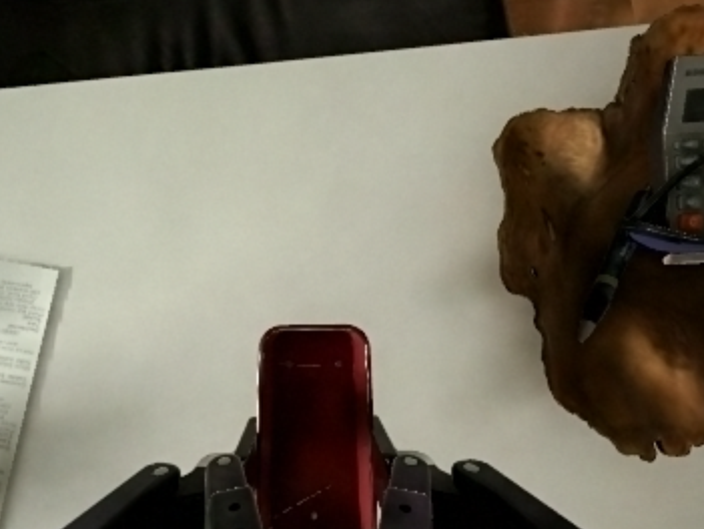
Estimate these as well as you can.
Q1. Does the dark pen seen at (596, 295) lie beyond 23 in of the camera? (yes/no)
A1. no

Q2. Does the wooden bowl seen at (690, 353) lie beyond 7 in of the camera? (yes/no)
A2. yes

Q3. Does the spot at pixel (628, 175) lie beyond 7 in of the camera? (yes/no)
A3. yes

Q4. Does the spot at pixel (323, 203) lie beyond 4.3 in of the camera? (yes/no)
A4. yes

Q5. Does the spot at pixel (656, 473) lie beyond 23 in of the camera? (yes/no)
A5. no

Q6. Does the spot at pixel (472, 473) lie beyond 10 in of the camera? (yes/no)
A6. no

